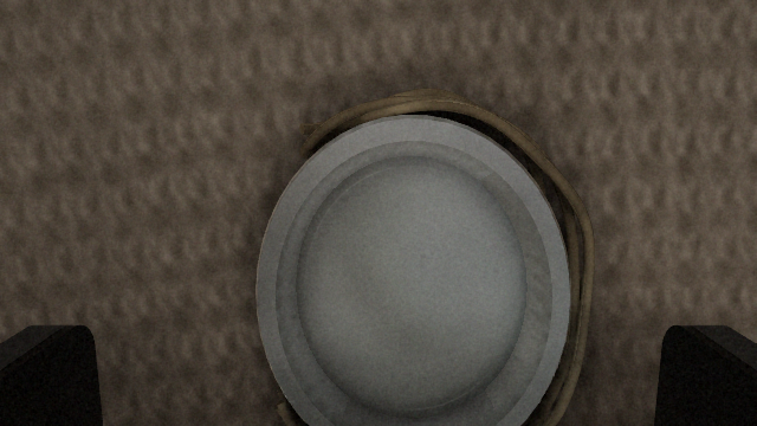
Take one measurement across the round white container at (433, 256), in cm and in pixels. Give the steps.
True span: about 6.5 cm
Edge pixels: (259, 256), (594, 256)
Span in pixels = 594 - 259 = 335 px
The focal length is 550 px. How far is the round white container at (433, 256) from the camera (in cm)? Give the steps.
Distance = focal length * true span / span in pixels = 550 * 6.5 / 335 = 10.7 cm
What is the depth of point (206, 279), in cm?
11.9
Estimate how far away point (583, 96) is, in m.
0.11
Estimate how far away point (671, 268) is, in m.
0.12
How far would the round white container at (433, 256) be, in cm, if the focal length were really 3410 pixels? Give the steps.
Distance = focal length * true span / span in pixels = 3410 * 6.5 / 335 = 66.2 cm
